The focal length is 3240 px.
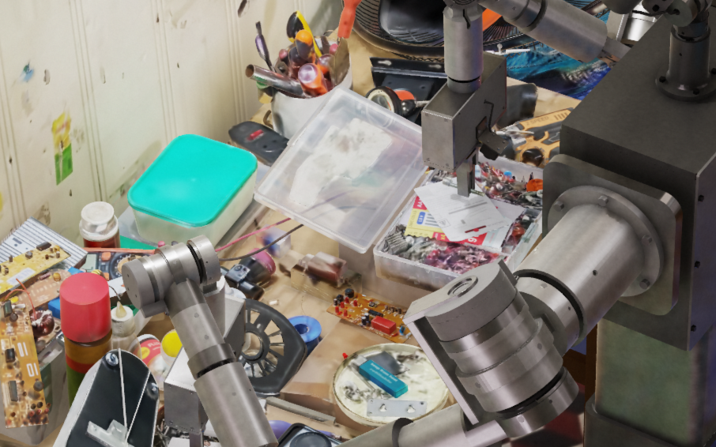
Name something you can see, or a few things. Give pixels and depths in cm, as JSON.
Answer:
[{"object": "brown circuit board", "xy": [384, 320], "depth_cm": 412.2}, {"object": "round tray", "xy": [413, 356], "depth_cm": 408.4}]

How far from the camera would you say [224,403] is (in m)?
3.61

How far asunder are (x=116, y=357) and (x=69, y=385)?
0.10m

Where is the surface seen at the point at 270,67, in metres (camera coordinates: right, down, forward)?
(-0.119, -0.212, 4.404)

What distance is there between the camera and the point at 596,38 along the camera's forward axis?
13.386ft

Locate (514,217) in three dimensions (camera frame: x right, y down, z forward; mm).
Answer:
(200, -8, 4146)

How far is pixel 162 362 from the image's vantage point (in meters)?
4.07

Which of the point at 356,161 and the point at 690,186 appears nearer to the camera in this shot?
the point at 690,186

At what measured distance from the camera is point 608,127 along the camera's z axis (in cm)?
348.5

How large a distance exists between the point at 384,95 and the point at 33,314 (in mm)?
651

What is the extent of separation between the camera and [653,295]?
3.51 m

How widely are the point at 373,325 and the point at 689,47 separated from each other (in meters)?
0.79

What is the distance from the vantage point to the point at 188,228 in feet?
13.81

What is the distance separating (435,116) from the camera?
399.4cm

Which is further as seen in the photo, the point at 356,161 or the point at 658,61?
the point at 356,161

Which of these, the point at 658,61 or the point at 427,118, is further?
the point at 427,118

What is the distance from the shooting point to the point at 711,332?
367.2cm

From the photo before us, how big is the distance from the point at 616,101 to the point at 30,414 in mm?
856
